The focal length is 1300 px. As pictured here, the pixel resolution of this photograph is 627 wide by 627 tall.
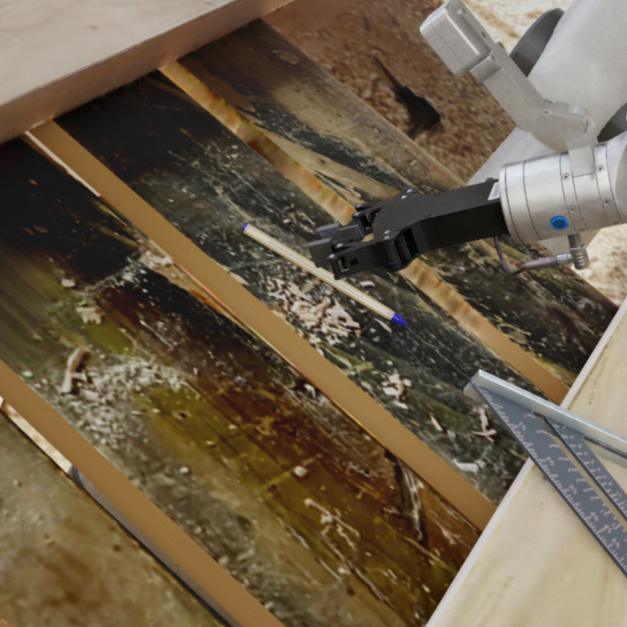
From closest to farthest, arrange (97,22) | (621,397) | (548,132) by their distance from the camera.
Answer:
(548,132) < (621,397) < (97,22)

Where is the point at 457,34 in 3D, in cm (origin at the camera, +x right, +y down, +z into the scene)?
(9.3, -18.0, 84.1)

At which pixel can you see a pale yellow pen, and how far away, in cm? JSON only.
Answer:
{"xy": [247, 229], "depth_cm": 97.3}

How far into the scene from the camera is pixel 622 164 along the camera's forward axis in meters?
0.851

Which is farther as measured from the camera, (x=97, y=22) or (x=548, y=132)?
(x=97, y=22)

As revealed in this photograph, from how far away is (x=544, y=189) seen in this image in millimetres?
869

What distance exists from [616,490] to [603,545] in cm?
5.5

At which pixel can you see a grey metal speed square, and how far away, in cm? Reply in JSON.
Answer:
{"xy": [586, 436], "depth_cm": 87.8}

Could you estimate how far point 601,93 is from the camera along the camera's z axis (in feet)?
4.220

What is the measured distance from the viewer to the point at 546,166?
34.43 inches

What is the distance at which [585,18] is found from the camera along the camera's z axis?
4.201 ft

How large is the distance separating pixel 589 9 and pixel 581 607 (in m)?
0.707

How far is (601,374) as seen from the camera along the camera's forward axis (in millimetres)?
974

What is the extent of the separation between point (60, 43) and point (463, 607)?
1.725ft

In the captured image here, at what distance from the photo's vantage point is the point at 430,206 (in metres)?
0.921

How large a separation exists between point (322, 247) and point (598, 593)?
31.7 cm

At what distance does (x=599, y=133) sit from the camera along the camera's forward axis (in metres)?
1.310

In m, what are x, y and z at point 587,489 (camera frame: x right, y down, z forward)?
(0.177, 0.114, 0.838)
